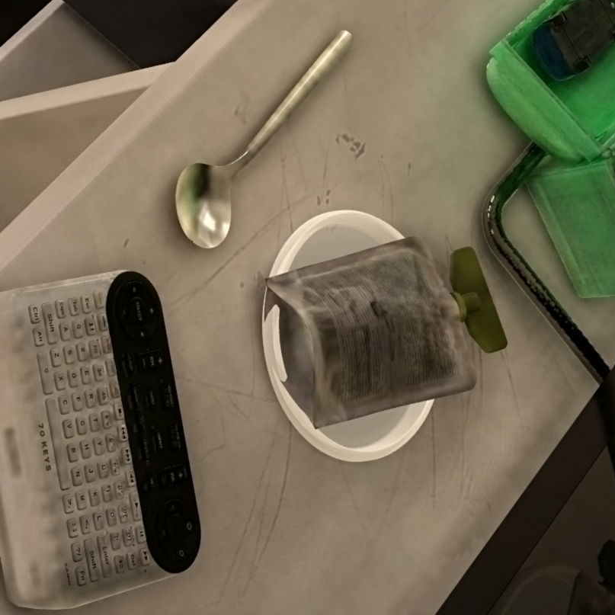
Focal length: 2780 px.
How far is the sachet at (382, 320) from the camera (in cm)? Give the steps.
Physical size ≈ 7.7 cm
Edges: (363, 250), (406, 405)
Apparent size = sqrt((406 - 363)^2 + (405 - 250)^2) = 161 px
Depth = focal length * physical size / apparent size = 2780 * 7.7 / 161 = 133.0 cm
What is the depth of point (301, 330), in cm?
127.0
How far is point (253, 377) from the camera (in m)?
1.270
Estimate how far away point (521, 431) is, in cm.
141.0
